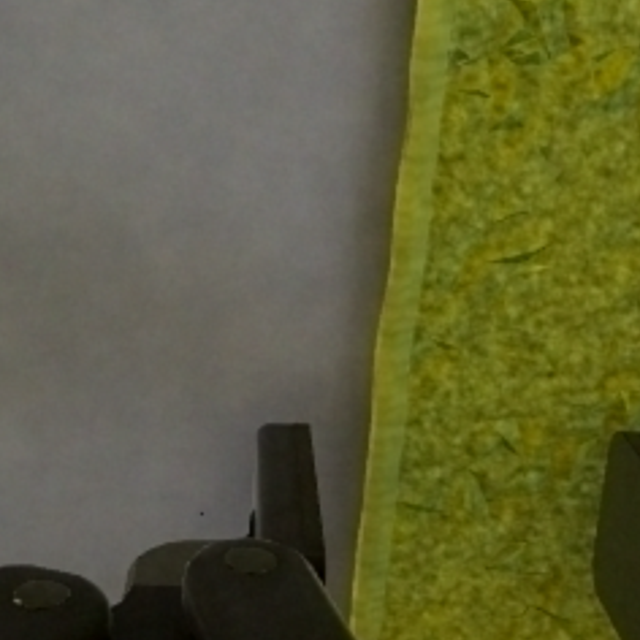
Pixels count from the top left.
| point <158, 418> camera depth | 18.6 cm. |
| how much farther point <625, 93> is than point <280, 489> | 2.6 cm. |
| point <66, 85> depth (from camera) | 17.1 cm. |
